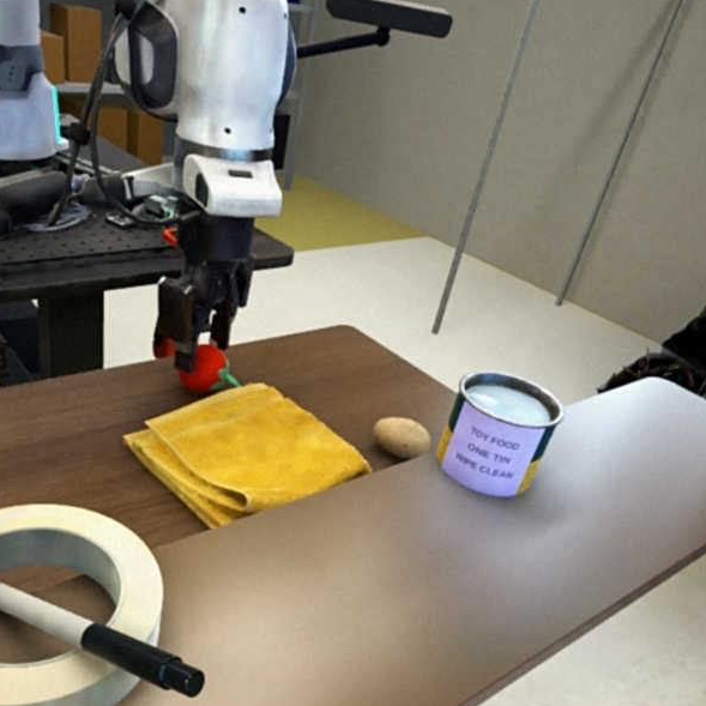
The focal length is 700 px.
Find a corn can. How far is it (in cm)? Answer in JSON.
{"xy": [494, 462], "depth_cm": 43.6}
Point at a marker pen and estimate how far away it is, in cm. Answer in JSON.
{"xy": [25, 611], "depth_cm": 29.7}
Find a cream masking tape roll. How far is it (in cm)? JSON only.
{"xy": [32, 539], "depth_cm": 33.5}
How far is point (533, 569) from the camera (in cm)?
39.7
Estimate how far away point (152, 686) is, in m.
0.299
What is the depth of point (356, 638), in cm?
33.7
